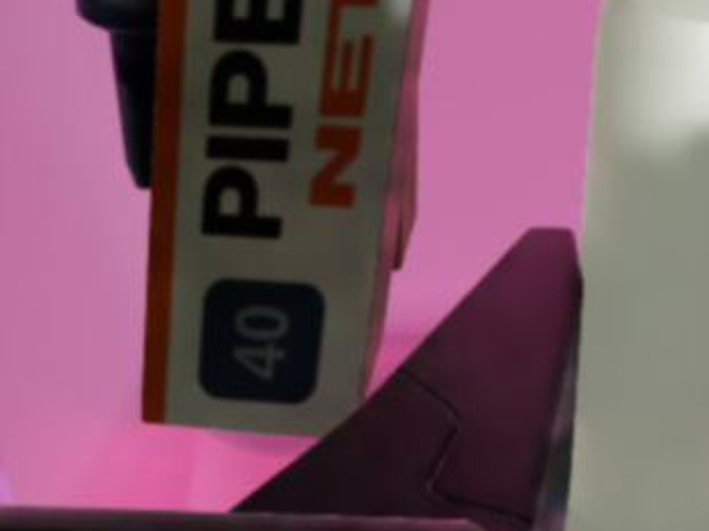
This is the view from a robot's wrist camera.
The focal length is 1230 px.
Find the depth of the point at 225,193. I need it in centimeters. Approx. 14.4 centimeters
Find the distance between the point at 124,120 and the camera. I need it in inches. Approx. 6.2 inches
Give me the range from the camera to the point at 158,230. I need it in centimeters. Approx. 14.8 centimeters
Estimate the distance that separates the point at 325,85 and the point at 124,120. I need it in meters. Approx. 0.033 meters
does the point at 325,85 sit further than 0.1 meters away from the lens Yes
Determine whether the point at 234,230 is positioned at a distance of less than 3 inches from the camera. No
